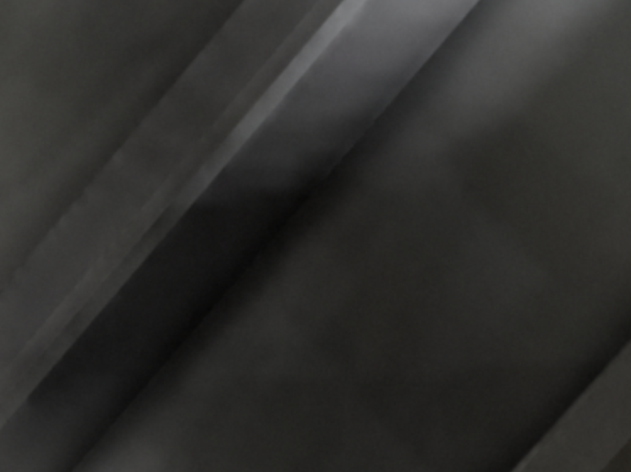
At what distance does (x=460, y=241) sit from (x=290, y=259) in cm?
1.7

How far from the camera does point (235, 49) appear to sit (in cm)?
10.6

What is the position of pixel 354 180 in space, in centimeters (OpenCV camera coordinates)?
(0.3, -0.5, 10.7)

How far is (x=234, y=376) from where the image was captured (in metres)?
0.11

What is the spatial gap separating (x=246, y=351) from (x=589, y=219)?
3.2 cm

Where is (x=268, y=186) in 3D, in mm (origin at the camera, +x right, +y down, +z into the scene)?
(-4, -4, 106)

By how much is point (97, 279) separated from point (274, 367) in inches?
0.65

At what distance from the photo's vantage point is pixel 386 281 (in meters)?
0.10

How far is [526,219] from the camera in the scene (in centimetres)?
9.6

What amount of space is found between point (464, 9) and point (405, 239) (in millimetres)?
21

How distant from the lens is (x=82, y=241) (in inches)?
4.23

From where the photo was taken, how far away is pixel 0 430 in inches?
4.15

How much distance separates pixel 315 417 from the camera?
0.10m

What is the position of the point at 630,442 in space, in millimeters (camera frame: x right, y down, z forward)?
(19, 12, 75)

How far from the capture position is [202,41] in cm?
13.3

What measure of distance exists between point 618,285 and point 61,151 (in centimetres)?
7.2

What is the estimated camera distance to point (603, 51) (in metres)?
0.10
